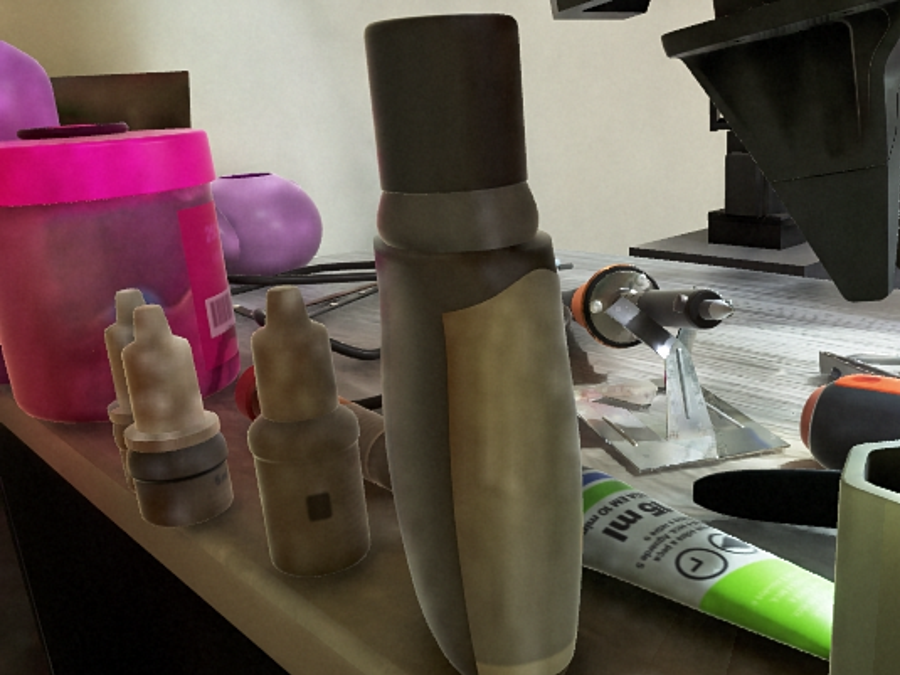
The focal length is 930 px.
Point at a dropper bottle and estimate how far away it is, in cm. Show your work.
Position in the image: (182, 482)
Endpoints: (175, 449), (189, 524)
Apparent size = sqrt((189 - 175)^2 + (524 - 449)^2) = 76 px
True size: about 2.2 cm
Distance from the camera = focal length * true size / apparent size = 930 * 2.2 / 76 = 26.9 cm
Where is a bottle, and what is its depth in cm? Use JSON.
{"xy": [497, 591], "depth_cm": 16.6}
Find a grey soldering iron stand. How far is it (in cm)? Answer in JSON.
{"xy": [710, 419], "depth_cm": 31.4}
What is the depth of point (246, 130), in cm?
64.3
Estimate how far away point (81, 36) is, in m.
0.560
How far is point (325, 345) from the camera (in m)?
0.220
